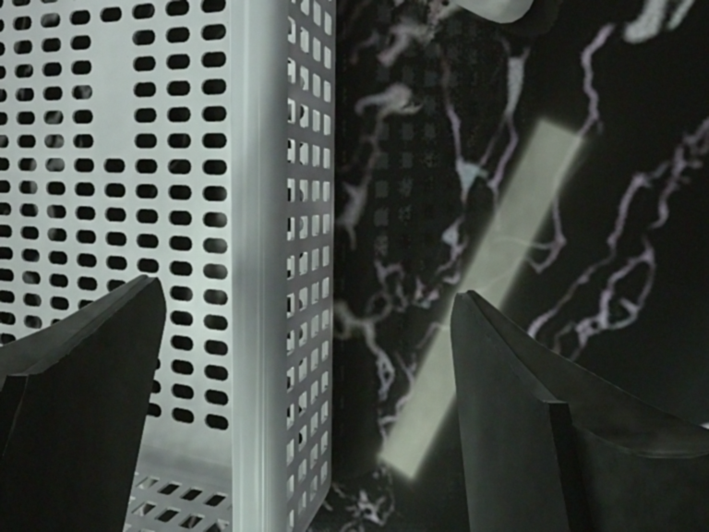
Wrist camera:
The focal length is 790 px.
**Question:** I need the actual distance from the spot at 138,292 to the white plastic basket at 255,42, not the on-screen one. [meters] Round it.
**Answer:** 0.06 meters

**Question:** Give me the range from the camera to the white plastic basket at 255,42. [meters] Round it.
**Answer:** 0.16 meters

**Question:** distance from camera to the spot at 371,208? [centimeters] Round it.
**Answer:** 27 centimeters

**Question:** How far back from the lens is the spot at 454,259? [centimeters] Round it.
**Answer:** 25 centimeters

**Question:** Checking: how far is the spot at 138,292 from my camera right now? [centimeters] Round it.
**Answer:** 13 centimeters

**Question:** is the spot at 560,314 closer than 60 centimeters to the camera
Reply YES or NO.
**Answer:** YES

